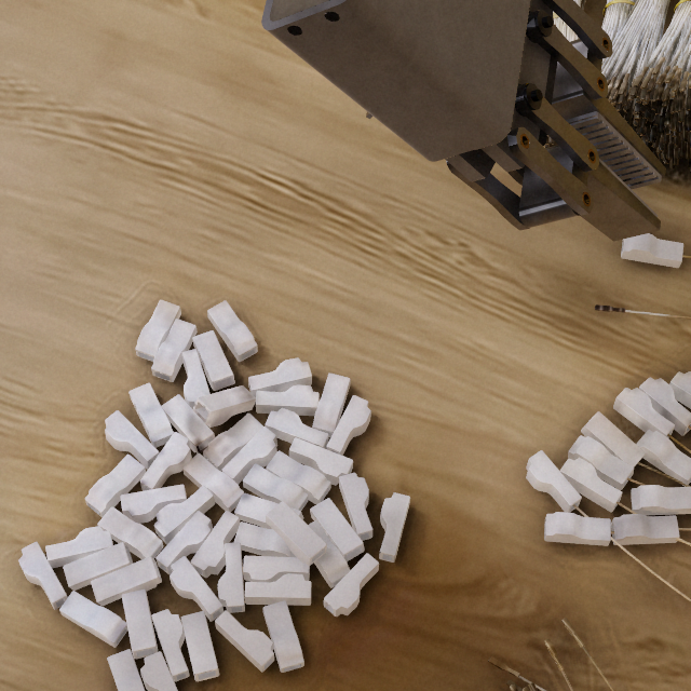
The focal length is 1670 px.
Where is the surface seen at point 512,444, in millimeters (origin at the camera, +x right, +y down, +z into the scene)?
(72, 42, 714)

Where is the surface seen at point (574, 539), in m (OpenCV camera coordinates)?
(0.095, 0.080, 0.689)

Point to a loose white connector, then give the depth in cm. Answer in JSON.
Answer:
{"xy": [290, 424], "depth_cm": 70.5}

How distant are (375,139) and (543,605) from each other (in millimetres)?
236

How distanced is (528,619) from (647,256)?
0.583 feet

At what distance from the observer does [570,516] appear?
2.258 feet

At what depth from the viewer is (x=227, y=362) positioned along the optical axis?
0.716 metres

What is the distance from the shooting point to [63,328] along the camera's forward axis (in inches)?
28.91

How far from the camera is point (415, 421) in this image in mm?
718

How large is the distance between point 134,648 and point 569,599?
0.584 feet

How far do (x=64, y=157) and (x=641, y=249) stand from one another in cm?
26.9

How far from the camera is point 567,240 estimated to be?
760 mm

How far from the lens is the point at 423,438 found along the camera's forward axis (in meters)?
0.715

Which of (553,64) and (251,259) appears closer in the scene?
(553,64)

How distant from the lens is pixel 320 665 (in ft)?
2.196

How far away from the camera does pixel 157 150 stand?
77.7cm

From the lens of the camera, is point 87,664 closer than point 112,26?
Yes

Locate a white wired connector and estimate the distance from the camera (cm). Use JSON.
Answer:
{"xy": [574, 528], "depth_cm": 68.7}
